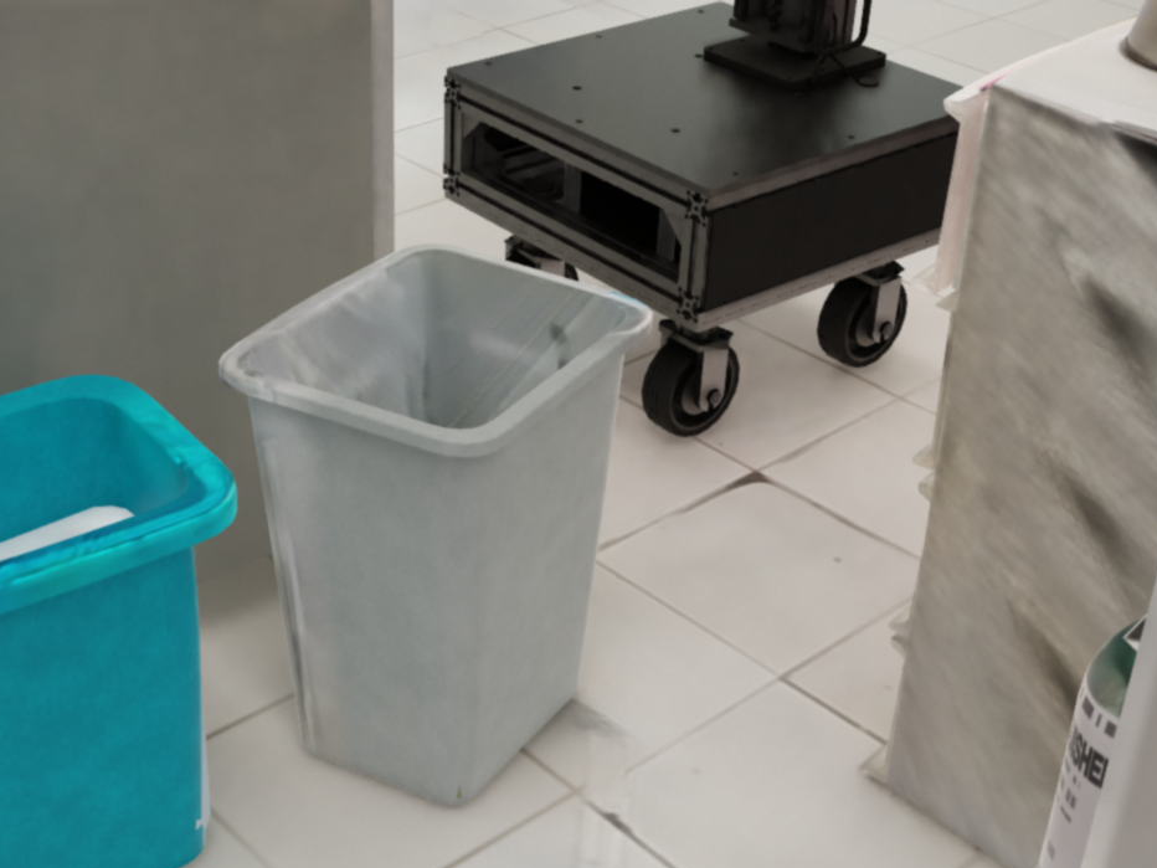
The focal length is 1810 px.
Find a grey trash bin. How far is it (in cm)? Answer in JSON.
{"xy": [430, 561], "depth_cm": 160.7}
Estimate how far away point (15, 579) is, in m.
1.379
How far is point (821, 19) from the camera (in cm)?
231.9
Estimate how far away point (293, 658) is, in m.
1.779
